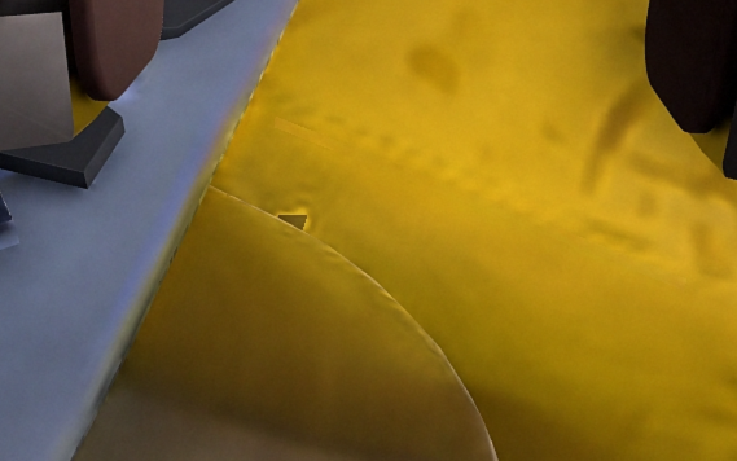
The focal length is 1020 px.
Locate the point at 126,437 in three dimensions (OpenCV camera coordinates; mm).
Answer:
(-41, 35, 175)

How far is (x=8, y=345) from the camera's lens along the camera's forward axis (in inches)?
6.74

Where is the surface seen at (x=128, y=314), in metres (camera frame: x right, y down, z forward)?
(-0.042, 0.015, 0.177)

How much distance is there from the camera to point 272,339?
19.0 centimetres

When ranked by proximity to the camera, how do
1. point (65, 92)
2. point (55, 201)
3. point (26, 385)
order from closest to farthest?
point (65, 92)
point (26, 385)
point (55, 201)

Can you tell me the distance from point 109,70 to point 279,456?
81 mm

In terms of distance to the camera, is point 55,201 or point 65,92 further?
point 55,201

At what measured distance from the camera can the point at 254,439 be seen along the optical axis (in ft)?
0.58

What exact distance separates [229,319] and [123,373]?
2.2cm

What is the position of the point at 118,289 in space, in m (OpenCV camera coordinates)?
(-0.044, 0.010, 0.180)

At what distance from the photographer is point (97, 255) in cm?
18.4

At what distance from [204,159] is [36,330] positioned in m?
0.05

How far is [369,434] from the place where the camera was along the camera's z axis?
0.18 meters

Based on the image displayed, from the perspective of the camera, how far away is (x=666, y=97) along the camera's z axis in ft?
0.43

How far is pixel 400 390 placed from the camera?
0.19m

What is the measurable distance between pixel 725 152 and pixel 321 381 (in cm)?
9.4

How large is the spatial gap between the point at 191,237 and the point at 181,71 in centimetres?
3.6

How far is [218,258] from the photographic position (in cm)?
20.0

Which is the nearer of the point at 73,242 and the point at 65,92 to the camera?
the point at 65,92

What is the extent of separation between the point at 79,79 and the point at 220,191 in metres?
0.10

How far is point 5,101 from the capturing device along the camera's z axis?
0.11 metres

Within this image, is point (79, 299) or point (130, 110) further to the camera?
point (130, 110)

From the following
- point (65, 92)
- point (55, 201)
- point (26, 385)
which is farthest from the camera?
point (55, 201)
